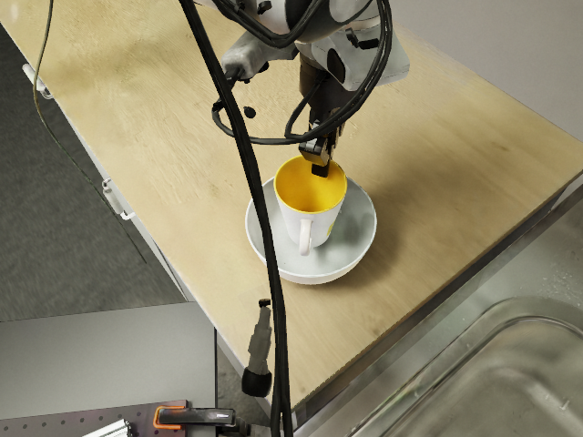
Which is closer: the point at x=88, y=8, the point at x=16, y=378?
The point at x=16, y=378.

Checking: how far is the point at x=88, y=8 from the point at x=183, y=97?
38.7 centimetres.

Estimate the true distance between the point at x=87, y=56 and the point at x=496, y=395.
96.4 centimetres.

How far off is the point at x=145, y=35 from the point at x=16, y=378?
68.7 centimetres.

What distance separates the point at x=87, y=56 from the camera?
94.3 centimetres.

